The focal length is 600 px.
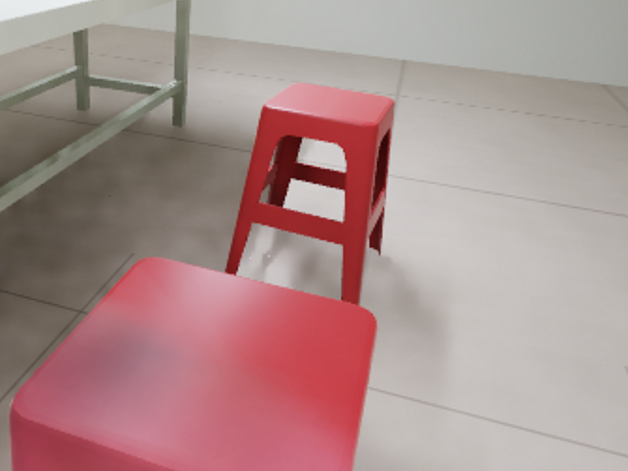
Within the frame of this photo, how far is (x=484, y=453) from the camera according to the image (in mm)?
1181

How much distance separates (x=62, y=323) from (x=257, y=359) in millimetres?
852

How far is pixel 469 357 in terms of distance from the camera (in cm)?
143.0

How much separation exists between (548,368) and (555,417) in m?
0.158

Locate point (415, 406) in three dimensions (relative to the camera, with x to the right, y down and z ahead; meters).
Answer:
(0.191, 0.339, 1.258)

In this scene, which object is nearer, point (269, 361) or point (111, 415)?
point (111, 415)

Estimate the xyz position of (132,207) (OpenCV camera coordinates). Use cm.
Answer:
(-57.4, -8.8, 182.9)

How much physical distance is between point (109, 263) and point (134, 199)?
1.305ft

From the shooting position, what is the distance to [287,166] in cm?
174.8

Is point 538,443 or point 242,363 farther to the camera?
point 538,443

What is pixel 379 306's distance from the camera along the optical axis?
1.552 m

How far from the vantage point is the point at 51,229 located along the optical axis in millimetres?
1635

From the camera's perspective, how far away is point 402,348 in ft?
4.653

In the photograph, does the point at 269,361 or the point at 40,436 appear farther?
the point at 269,361

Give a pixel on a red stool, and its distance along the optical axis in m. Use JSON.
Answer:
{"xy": [154, 364], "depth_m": 0.572}

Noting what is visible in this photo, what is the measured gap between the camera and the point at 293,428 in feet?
1.752

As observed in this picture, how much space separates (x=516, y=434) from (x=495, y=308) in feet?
1.439

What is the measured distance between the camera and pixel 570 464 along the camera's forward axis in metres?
1.198
